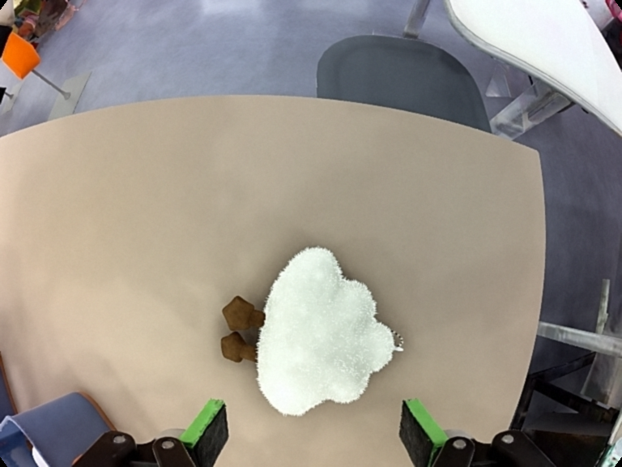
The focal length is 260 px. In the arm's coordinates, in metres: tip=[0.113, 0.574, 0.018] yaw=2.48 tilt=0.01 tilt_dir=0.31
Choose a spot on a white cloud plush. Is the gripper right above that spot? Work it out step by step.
White cloud plush: pixel (306, 360)
Going straight down, the gripper lands at: (313, 398)
Offset right in the picture: about -0.004 m
Offset up in the picture: about 0.028 m
Picture right, in the arm's axes = (cos(yaw), sin(yaw)) = (cos(2.48), sin(2.48)) = (-0.789, 0.614)
Picture up, in the arm's axes = (-sin(yaw), cos(yaw)) = (-0.614, -0.789)
Move = offset right * picture right + offset up * picture up = -0.004 * (-0.789, 0.614) + 0.028 * (-0.614, -0.789) = (-0.014, -0.025) m
New position = tip + move = (0.113, 0.574) + (-0.014, -0.025) = (0.099, 0.549) m
Distance to move = sqrt((-0.014)^2 + (-0.025)^2) = 0.029 m
Lined up (within 0.02 m)? 0.029 >= 0.02, so no
